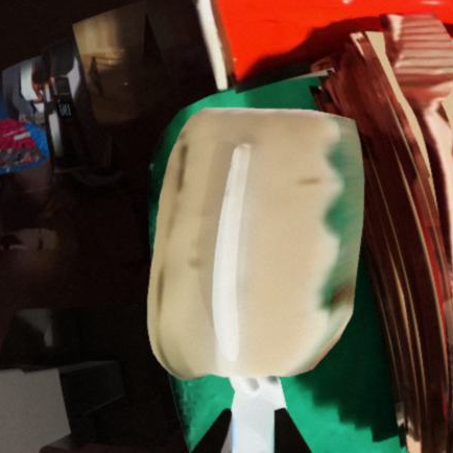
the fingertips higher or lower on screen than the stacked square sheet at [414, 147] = lower
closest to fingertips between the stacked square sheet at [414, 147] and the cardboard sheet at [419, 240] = cardboard sheet
